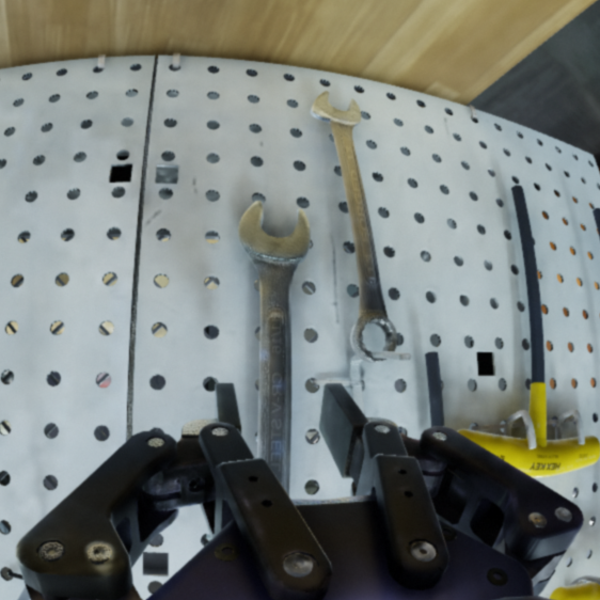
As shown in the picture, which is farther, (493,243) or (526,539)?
(493,243)

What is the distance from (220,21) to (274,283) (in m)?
0.177

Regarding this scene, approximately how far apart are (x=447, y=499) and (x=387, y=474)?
1.82 inches

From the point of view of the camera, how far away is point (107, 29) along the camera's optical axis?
21.5cm

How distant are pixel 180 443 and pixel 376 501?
0.060 meters

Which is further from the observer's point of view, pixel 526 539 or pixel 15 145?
pixel 15 145

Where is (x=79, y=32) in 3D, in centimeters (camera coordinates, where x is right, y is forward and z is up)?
(-12.9, 21.1, 18.1)

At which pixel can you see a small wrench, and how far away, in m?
(362, 247), 0.207 m

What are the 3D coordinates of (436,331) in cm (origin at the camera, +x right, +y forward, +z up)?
(7.9, 23.7, -1.6)

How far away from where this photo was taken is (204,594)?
60 millimetres

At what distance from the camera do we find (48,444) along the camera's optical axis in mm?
162

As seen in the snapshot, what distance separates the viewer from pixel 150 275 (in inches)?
7.86

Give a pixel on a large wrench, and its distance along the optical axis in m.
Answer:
(266, 254), 0.200 m

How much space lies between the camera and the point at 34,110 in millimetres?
210

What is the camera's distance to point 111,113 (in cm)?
22.1

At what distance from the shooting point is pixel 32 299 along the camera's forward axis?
0.180 metres

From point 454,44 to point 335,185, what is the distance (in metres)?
0.146

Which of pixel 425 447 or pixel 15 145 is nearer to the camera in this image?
pixel 425 447

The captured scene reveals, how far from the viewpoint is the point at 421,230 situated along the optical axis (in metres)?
0.255
